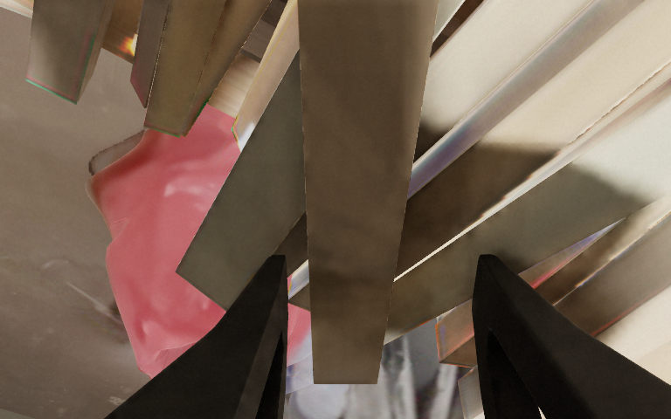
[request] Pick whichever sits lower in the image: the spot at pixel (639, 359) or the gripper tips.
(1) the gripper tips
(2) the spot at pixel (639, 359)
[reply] 2
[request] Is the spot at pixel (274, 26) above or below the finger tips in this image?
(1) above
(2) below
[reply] 1
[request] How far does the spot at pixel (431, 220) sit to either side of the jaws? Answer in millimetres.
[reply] right by 10 millimetres
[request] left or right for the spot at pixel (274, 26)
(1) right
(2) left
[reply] 2
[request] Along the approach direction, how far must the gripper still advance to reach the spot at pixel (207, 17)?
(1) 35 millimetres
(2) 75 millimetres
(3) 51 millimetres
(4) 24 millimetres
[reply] 1
